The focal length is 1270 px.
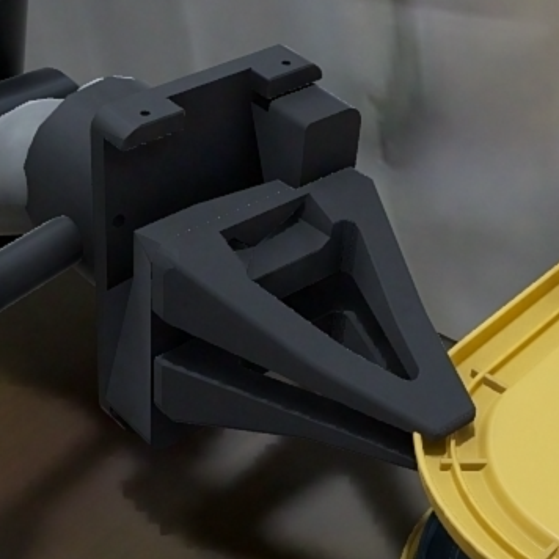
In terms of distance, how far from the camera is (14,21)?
0.42 m

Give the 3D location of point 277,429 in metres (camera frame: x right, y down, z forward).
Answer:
(-0.001, 0.037, 0.316)

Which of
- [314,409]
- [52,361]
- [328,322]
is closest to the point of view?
[314,409]

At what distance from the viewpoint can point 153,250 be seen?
310 millimetres

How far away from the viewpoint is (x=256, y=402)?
31.5 cm

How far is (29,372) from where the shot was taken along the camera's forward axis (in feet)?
1.44

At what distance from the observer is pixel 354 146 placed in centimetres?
34.1

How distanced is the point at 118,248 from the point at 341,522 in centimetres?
10.9

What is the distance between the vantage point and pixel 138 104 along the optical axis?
31.3 centimetres

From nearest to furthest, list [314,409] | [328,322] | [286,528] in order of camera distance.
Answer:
[314,409]
[328,322]
[286,528]

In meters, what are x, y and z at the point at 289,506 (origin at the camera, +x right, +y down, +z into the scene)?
(0.003, 0.068, 0.381)

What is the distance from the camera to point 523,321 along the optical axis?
1.113 feet

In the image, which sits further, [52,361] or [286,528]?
[52,361]

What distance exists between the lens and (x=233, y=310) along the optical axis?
0.30 meters

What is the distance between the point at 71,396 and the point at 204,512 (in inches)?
2.89

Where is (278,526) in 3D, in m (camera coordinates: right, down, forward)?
(0.000, 0.073, 0.375)

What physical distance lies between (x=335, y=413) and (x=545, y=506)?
0.06 meters

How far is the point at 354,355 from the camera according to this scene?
303 millimetres

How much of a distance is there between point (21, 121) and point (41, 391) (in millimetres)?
105

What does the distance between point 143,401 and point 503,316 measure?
0.323 feet

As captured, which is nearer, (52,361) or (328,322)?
(328,322)

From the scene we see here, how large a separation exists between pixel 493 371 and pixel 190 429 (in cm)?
8.9
